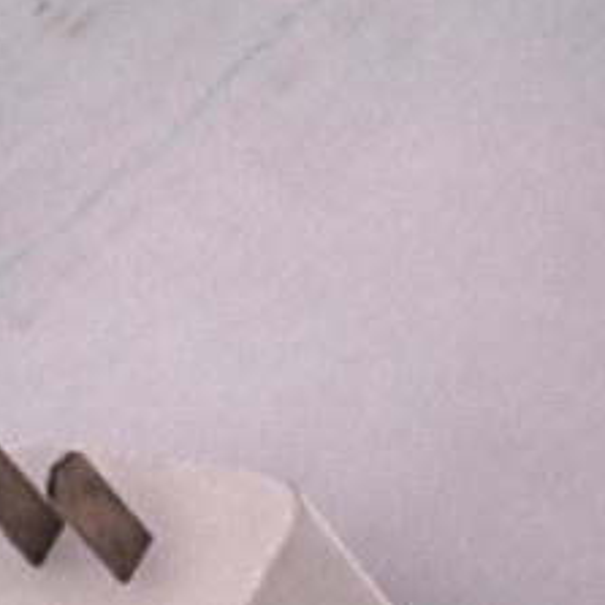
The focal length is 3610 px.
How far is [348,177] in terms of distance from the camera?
487mm

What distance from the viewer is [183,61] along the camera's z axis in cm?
52.2

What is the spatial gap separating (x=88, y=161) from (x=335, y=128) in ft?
0.138

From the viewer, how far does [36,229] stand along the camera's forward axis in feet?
1.684

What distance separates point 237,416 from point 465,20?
68mm

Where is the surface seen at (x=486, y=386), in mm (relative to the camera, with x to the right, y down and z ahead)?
(23, 10, 448)

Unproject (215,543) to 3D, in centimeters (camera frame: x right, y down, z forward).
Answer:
(-0.9, 2.5, 37.7)

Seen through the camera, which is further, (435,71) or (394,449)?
(435,71)

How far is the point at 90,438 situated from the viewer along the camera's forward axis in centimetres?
47.8

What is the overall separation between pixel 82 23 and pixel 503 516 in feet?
0.459

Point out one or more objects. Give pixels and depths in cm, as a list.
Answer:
- white usb charger plug (137, 603): 37.7 cm

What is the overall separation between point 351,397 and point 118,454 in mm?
70

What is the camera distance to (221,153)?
0.504 meters

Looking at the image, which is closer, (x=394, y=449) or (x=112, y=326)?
(x=394, y=449)

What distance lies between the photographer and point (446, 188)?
476 millimetres

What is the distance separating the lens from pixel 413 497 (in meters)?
0.441

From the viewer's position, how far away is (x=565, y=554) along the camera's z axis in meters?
0.423
